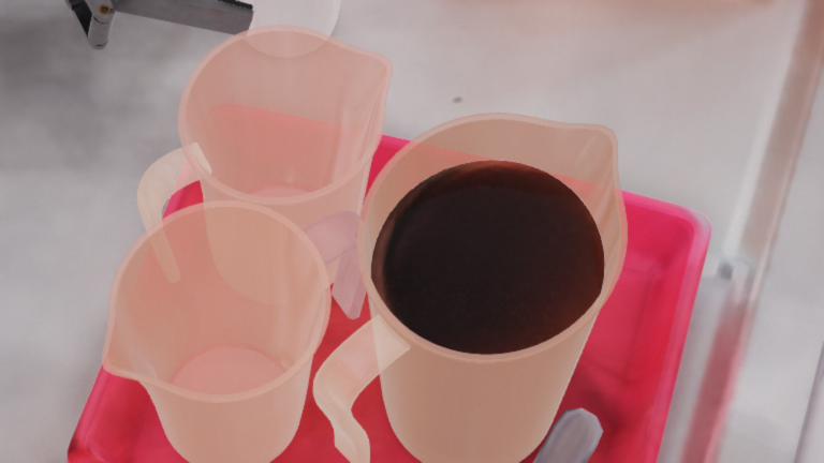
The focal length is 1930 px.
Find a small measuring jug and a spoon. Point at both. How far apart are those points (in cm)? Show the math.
Small measuring jug: pixel (243, 377), depth: about 95.3 cm
Spoon: pixel (577, 433), depth: about 75.7 cm
Gap across the image: about 14.9 cm
Depth gap = 95.3 - 75.7 = 19.6 cm
Total distance = sqrt(gap across the image^2 + depth gap^2) = sqrt(14.9^2 + 19.6^2) = 24.6 cm
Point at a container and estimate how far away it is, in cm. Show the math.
Location: (468, 255)
Opposite edges: (357, 260), (593, 326)
Size in the image = sqrt((593 - 357)^2 + (326 - 260)^2) = 245 px
True size: about 10.1 cm
Distance = focal length * true size / size in the image = 1930 * 10.1 / 245 = 79.6 cm
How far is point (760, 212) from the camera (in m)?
1.011
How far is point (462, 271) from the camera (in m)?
0.831
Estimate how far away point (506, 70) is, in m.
1.048
